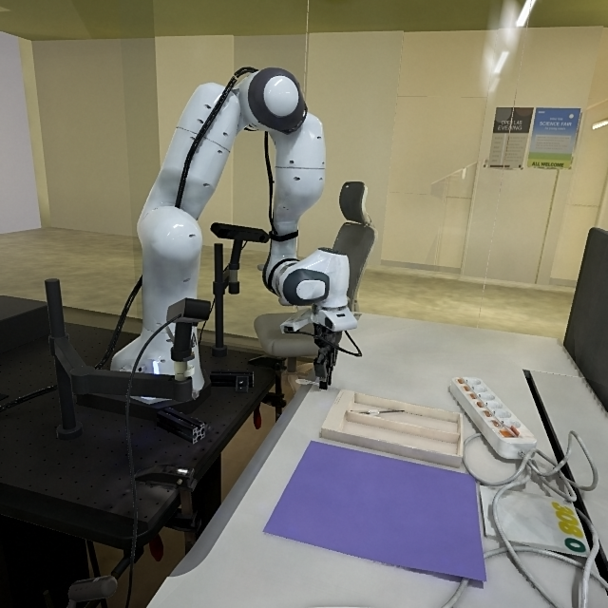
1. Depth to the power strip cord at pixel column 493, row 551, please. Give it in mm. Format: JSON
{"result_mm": 692}
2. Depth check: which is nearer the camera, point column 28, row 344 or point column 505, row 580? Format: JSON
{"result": "point column 505, row 580"}
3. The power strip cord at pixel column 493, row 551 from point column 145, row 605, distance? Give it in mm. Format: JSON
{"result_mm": 1131}
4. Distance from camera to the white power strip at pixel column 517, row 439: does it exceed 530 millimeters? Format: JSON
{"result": true}
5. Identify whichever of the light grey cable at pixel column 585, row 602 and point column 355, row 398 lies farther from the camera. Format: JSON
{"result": "point column 355, row 398"}
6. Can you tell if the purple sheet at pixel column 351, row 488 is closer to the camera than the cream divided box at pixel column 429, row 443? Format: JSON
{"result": true}
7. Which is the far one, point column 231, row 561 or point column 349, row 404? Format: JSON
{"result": "point column 349, row 404"}
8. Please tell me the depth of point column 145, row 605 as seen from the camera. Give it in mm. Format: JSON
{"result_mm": 1360}
